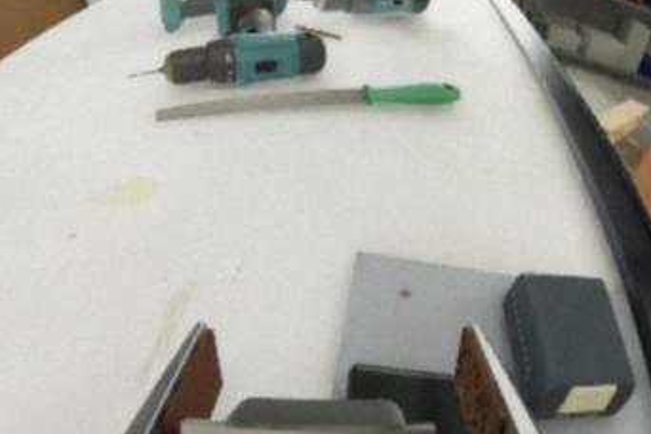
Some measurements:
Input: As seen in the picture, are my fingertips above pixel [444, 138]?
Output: No.
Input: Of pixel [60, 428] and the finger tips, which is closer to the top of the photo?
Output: The finger tips are nearer the top of the photo than pixel [60, 428].
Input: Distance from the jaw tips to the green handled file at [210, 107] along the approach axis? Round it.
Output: The green handled file is 29 centimeters ahead.
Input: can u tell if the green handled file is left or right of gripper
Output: Confirmed: left.
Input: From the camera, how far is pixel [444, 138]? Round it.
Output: Depth: 40 centimeters.
